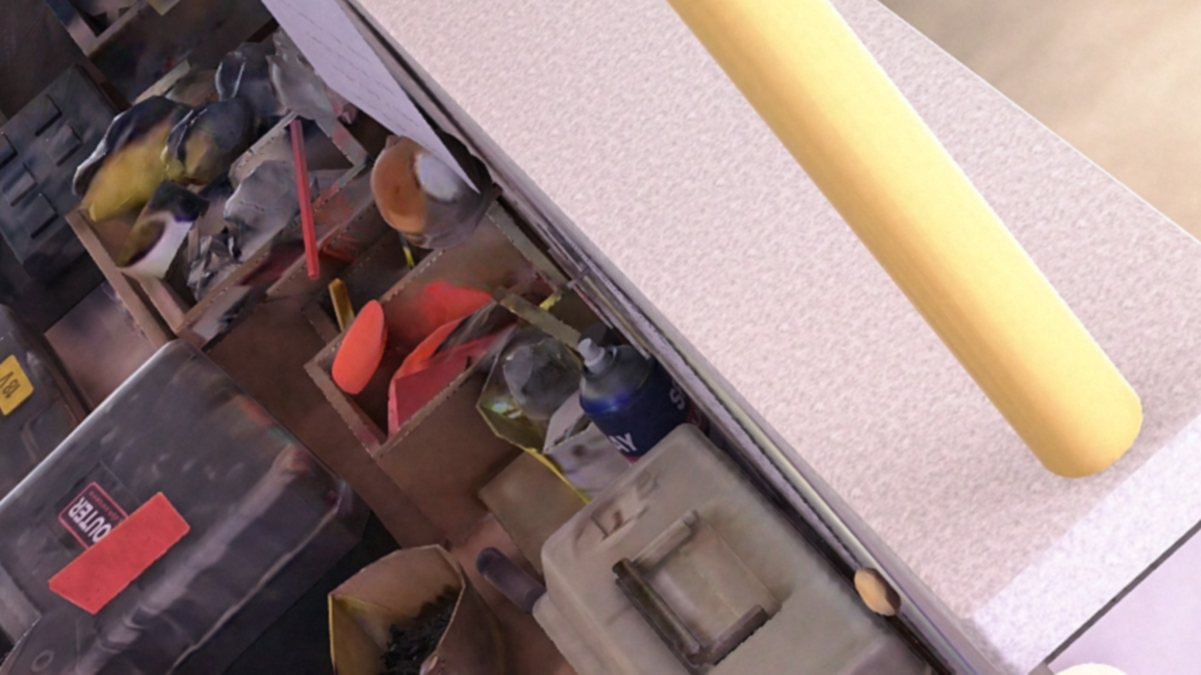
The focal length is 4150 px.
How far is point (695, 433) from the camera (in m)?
2.89
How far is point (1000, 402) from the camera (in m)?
1.51
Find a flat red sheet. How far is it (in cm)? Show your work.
Location: (131, 547)
Edge pixels: (68, 600), (177, 511)
Span in pixels = sqrt((177 - 68)**2 + (600 - 511)**2) = 141 px
True span ~ 10.9 cm
Distance from the camera = focal length * true span / span in pixels = 4150 * 10.9 / 141 = 320.8 cm
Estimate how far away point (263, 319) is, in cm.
350.9
